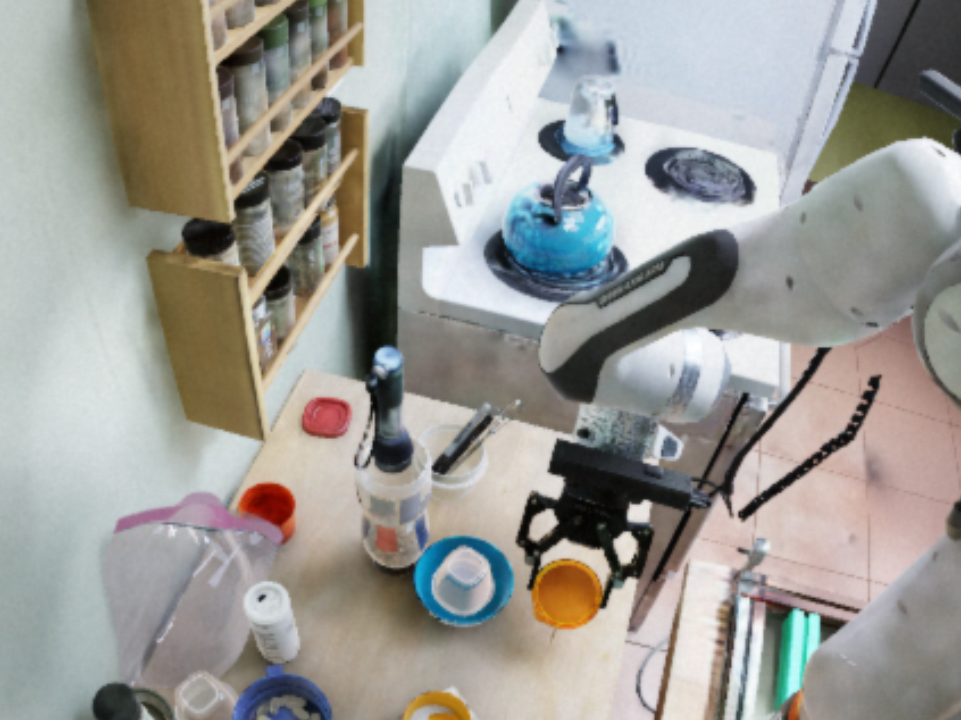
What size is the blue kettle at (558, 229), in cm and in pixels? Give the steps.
Physical span ≈ 17.0 cm
Edges: (538, 180), (577, 272)
Apparent span = √((577 − 538)² + (272 − 180)²) = 100 px
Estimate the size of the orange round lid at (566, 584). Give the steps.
Physical span ≈ 7.8 cm
Edges: (566, 559), (566, 628)
Apparent span = 628 − 559 = 69 px
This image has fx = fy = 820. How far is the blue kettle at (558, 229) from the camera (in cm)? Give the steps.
Distance from the camera = focal length × physical span ÷ apparent span = 820 × 17.0 ÷ 100 = 139.4 cm
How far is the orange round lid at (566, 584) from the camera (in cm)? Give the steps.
Distance from the camera = focal length × physical span ÷ apparent span = 820 × 7.8 ÷ 69 = 92.7 cm
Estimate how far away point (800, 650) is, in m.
0.95
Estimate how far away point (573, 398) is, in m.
0.72
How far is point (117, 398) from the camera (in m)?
0.72
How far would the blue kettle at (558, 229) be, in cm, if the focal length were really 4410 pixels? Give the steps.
Distance from the camera = focal length × physical span ÷ apparent span = 4410 × 17.0 ÷ 100 = 749.7 cm
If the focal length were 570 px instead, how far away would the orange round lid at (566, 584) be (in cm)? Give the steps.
Distance from the camera = focal length × physical span ÷ apparent span = 570 × 7.8 ÷ 69 = 64.4 cm
